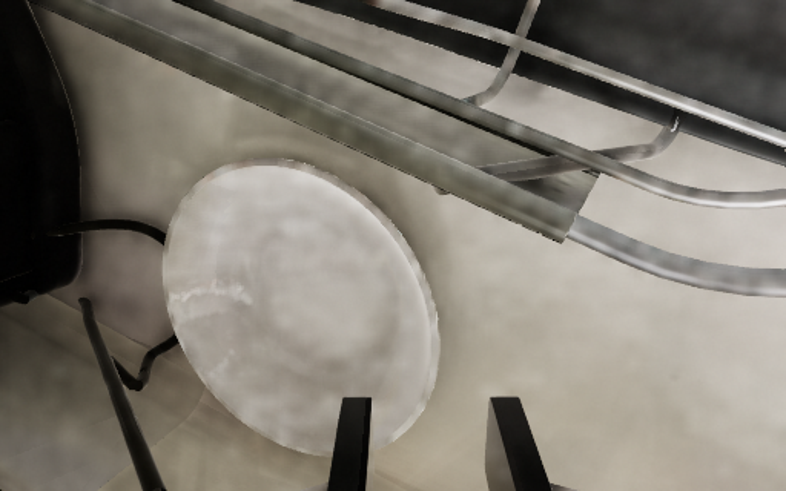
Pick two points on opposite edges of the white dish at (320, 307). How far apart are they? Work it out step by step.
True size ≈ 13.6 cm
Edge pixels: (187, 193), (415, 421)
Size in pixels = √((415 − 187)² + (421 − 193)²) = 322 px
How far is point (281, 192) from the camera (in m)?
0.237
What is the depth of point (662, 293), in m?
0.201
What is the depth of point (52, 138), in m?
0.283
